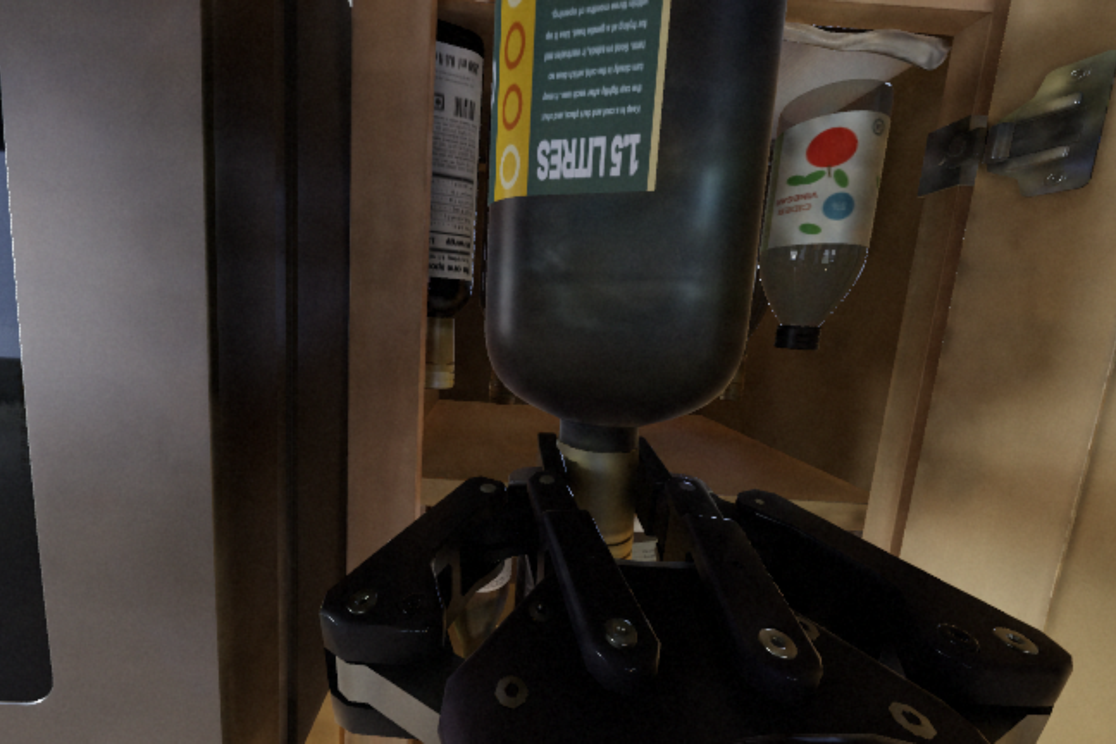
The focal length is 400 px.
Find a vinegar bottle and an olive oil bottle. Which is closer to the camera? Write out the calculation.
Vinegar bottle: pixel (817, 257), depth ≈ 29.1 cm
Olive oil bottle: pixel (651, 167), depth ≈ 10.2 cm
Compare the depths: 10.2 < 29.1
Closer: olive oil bottle
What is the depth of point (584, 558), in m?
0.085
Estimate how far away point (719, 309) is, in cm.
10.2
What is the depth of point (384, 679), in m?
0.071
